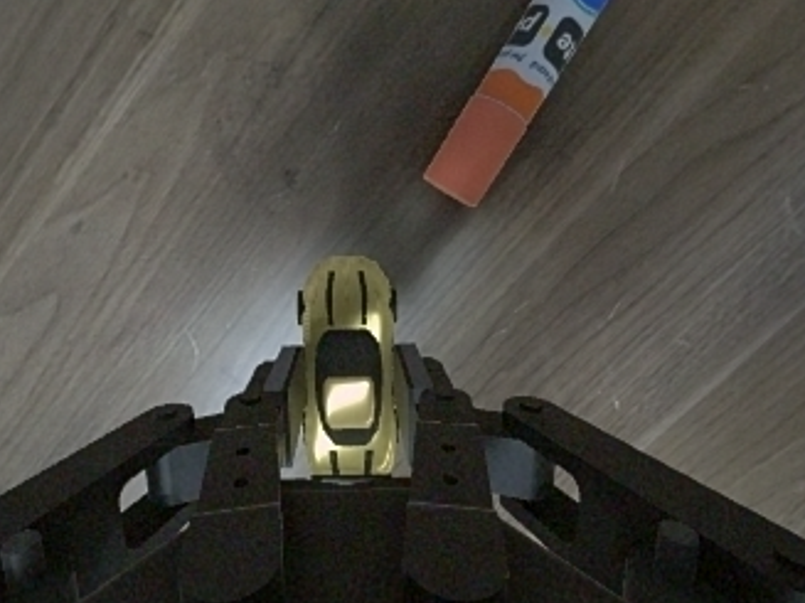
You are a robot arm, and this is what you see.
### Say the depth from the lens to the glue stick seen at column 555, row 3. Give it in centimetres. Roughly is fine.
Somewhere near 17 cm.

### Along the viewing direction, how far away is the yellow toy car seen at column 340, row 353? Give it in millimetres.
That's 144 mm.

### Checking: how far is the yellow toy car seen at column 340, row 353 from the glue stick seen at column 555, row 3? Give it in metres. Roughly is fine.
Approximately 0.14 m.

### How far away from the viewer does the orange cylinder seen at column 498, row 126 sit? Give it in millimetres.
176 mm, roughly.

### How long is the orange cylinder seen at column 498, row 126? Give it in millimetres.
Estimated 37 mm.

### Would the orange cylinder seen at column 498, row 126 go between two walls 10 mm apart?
No.

